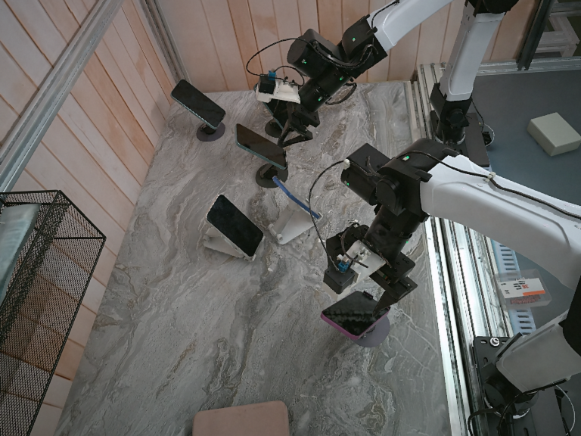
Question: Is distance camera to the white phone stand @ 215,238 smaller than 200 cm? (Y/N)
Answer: Y.

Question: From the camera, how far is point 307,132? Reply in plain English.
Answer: The distance between the lens and point 307,132 is 87.0 cm.

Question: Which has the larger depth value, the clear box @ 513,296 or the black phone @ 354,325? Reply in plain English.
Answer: Of the two, the clear box @ 513,296 and the black phone @ 354,325, the farther is the clear box.

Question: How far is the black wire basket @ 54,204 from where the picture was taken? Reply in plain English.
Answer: As far as I can tell, the black wire basket @ 54,204 is 56.0 cm from the camera.

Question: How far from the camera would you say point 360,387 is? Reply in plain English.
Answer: Point 360,387 appears at a camera distance of 73.3 cm.

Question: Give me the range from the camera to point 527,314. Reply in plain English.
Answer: Point 527,314 lies at roughly 76.9 cm from the camera.

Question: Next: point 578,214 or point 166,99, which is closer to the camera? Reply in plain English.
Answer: Weighing point 578,214 against point 166,99 for camera distance, the nearer is point 578,214.

